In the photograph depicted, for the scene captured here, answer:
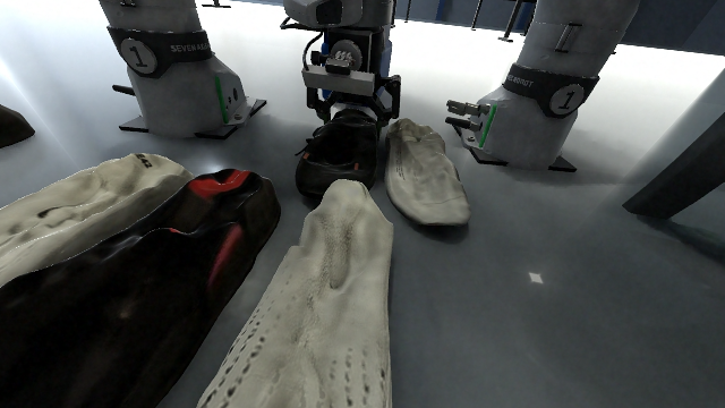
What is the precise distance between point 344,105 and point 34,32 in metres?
1.45

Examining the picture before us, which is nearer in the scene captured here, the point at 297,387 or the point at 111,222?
the point at 297,387

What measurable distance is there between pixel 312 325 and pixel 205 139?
1.247ft

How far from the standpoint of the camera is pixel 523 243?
269 millimetres

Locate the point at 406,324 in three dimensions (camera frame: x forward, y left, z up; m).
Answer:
(0.187, -0.034, -0.095)

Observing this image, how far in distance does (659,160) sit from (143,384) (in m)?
0.83

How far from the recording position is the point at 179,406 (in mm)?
140

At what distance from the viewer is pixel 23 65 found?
625mm

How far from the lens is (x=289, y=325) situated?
0.14 metres

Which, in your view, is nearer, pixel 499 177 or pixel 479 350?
pixel 479 350

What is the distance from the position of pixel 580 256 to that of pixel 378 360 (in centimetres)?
26.0

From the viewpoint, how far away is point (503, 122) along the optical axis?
0.40 metres

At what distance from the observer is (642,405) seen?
159 millimetres

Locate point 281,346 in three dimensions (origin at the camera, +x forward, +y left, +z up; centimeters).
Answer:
(13.2, 4.5, -7.9)

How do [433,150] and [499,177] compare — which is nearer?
[433,150]

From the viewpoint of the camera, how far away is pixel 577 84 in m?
0.33

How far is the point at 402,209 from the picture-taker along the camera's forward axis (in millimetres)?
280
